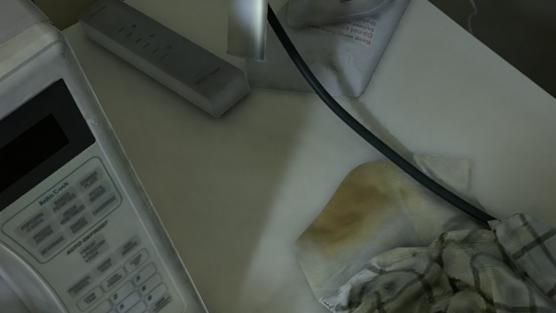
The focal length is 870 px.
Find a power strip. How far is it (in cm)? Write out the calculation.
Location: (190, 82)
Opposite edges: (149, 75), (176, 32)
Apparent span = sqrt((176 - 149)^2 + (75 - 32)^2) = 51 px
True span: about 5.0 cm
Depth = focal length * true span / apparent span = 870 * 5.0 / 51 = 85.3 cm
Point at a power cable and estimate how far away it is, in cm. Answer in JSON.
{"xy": [345, 114], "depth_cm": 75.0}
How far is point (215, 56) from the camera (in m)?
0.840
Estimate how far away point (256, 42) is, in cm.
68.0
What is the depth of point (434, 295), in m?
0.650
